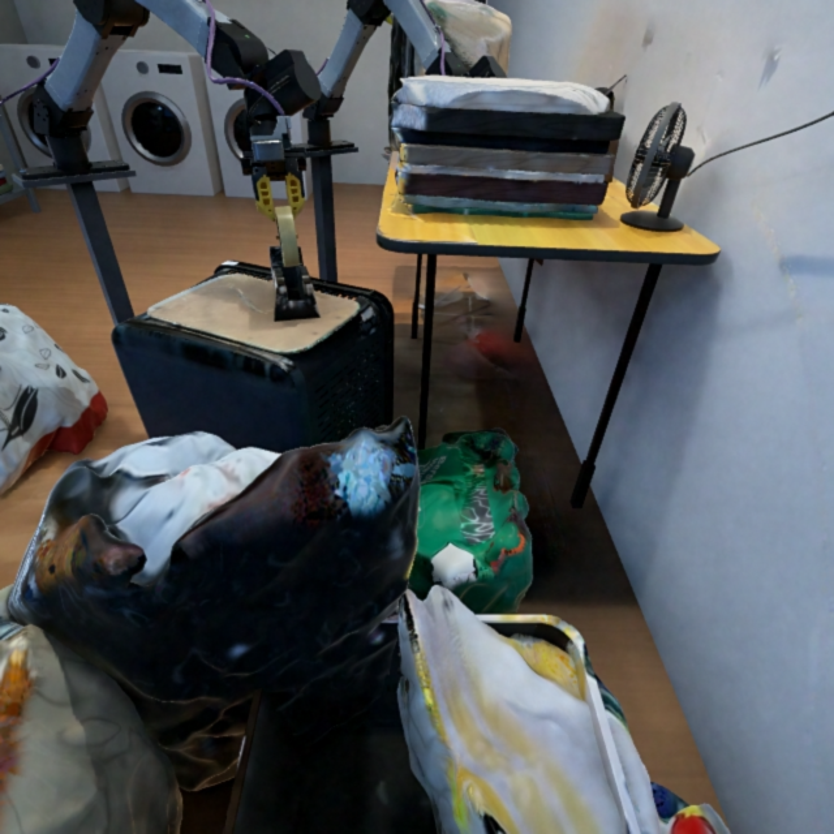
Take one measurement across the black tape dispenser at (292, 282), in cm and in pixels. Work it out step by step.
Actual span: about 6.3 cm
Edge pixels: (272, 284), (311, 281)
Span in the image = sqrt((311 - 272)^2 + (284 - 281)^2) = 39 px
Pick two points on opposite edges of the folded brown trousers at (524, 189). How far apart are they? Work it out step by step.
Actual span: about 37.5 cm
Edge pixels: (396, 182), (605, 194)
Span in the image = sqrt((605 - 396)^2 + (194 - 182)^2) = 209 px
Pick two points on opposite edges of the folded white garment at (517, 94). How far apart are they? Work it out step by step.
Actual span: about 34.9 cm
Edge pixels: (400, 89), (608, 99)
Span in the image = sqrt((608 - 400)^2 + (99 - 89)^2) = 208 px
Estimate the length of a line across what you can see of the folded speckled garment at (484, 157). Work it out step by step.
Actual span: about 36.5 cm
Edge pixels: (400, 154), (613, 163)
Span in the image = sqrt((613 - 400)^2 + (163 - 154)^2) = 213 px
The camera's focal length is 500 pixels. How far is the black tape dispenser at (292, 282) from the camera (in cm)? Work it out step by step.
Distance from the camera = focal length * actual span / span in the image = 500 * 6.3 / 39 = 80.8 cm
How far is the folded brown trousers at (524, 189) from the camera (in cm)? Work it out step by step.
Distance from the camera = focal length * actual span / span in the image = 500 * 37.5 / 209 = 89.7 cm
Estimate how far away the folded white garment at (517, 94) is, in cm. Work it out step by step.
Distance from the camera = focal length * actual span / span in the image = 500 * 34.9 / 208 = 83.9 cm
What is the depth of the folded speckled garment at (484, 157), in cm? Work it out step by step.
Distance from the camera = focal length * actual span / span in the image = 500 * 36.5 / 213 = 85.7 cm
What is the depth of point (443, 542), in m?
0.859
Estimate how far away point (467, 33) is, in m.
1.178
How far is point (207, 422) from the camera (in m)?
0.901
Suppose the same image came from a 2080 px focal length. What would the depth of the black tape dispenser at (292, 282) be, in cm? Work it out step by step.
Distance from the camera = focal length * actual span / span in the image = 2080 * 6.3 / 39 = 336.0 cm
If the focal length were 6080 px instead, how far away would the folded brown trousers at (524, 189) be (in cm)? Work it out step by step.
Distance from the camera = focal length * actual span / span in the image = 6080 * 37.5 / 209 = 1090.9 cm
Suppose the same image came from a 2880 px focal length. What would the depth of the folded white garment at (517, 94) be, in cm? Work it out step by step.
Distance from the camera = focal length * actual span / span in the image = 2880 * 34.9 / 208 = 483.2 cm
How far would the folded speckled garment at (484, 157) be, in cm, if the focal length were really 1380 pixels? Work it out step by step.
Distance from the camera = focal length * actual span / span in the image = 1380 * 36.5 / 213 = 236.5 cm
